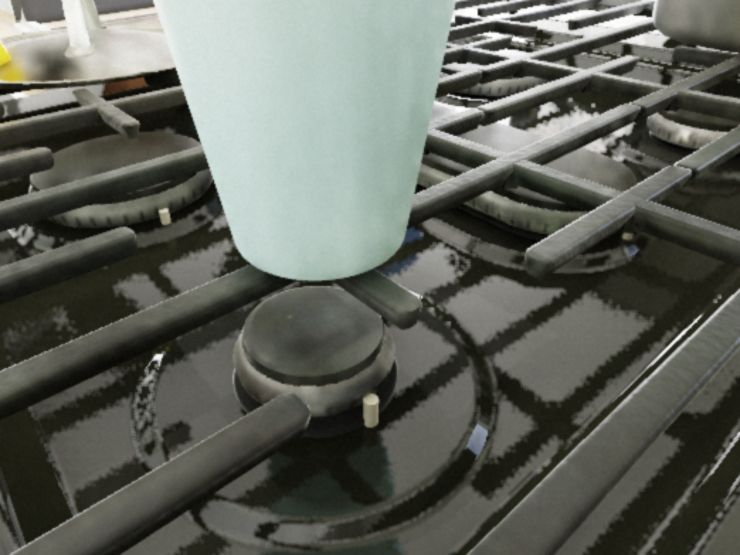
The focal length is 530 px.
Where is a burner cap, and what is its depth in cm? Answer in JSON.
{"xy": [338, 339], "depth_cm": 18.4}
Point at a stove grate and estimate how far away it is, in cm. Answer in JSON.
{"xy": [491, 70], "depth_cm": 34.2}
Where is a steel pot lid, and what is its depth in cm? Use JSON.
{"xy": [128, 55], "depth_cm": 36.5}
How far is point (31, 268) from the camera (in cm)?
16.5
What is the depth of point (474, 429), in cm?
18.3
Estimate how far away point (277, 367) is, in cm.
17.5
